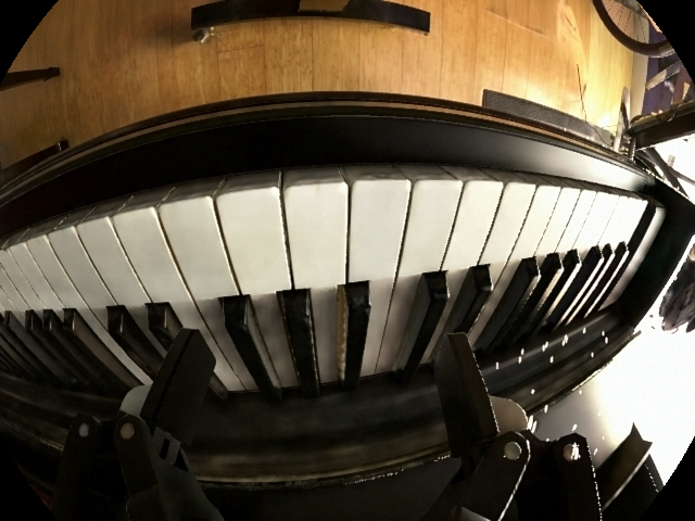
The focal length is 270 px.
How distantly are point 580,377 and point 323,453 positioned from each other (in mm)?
236

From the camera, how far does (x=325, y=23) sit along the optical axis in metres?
0.551

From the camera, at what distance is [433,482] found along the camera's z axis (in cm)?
12.8

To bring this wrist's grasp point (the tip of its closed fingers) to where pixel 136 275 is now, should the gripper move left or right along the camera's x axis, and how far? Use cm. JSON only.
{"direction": "left", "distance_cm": 8.4}

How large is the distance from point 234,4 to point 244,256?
2.290 feet

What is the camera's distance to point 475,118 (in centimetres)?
10.4

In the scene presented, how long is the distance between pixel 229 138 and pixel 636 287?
1.473 ft

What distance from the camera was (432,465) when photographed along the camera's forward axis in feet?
0.427

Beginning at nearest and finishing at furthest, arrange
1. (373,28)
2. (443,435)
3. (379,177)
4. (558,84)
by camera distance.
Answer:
(379,177), (443,435), (373,28), (558,84)

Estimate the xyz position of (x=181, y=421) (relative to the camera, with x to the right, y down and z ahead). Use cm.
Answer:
(-5.3, 5.2, 6.4)

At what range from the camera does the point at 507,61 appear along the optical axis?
2.193ft

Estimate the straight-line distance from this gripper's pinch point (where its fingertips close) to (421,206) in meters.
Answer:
0.060

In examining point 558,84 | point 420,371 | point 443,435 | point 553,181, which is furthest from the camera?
point 558,84

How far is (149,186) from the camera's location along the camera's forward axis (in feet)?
0.297

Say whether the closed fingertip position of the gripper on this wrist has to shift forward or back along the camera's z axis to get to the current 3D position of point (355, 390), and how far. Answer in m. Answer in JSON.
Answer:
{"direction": "forward", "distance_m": 0.077}

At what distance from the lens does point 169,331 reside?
0.346ft

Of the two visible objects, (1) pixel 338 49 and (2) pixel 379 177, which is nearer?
(2) pixel 379 177

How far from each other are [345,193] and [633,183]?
29.6 centimetres

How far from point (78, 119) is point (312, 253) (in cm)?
108.9

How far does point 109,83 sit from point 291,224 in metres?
0.986

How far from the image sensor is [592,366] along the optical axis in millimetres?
172

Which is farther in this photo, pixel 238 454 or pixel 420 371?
pixel 420 371

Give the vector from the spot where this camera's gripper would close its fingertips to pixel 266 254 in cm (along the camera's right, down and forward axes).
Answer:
(-2.2, -2.6, 0.2)

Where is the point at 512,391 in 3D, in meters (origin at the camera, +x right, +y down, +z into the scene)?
(0.138, 0.109, 0.176)

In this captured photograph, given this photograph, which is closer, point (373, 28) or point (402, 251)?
point (402, 251)

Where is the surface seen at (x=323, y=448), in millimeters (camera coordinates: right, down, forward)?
(-16, 127, 149)

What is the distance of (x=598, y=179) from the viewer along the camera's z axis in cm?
13.6
